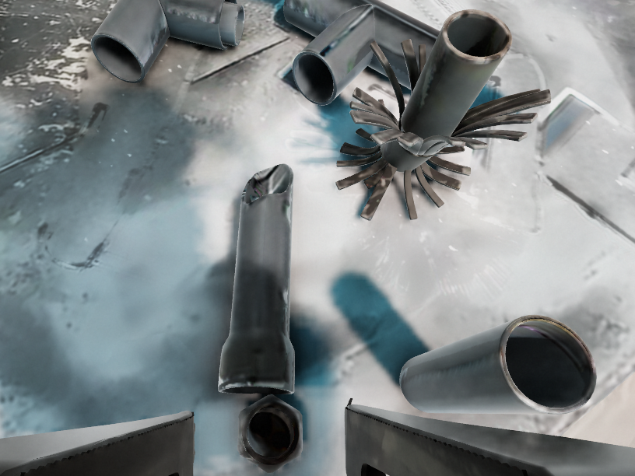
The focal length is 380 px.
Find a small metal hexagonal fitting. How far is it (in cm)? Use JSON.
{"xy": [278, 423], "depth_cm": 14.3}
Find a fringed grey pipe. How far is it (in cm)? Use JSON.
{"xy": [442, 114], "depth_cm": 13.2}
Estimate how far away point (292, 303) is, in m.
0.16
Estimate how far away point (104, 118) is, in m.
0.20
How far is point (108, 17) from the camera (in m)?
0.18
